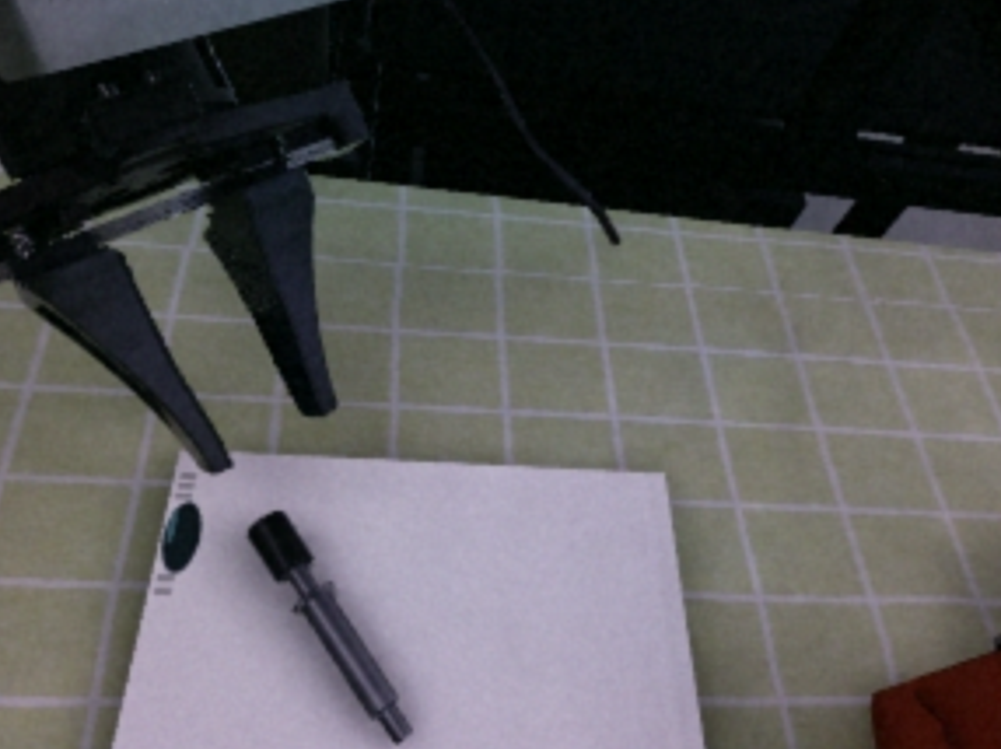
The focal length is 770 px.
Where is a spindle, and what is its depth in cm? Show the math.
Location: (285, 554)
Opposite edges: (259, 518), (406, 738)
Apparent span = sqrt((406 - 259)**2 + (738 - 518)**2) = 265 px
Physical span ~ 8.4 cm
Depth = focal length * physical span / apparent span = 770 * 8.4 / 265 = 24.4 cm
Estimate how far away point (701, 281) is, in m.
0.383
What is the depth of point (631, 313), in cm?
36.6
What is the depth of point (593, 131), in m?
0.499
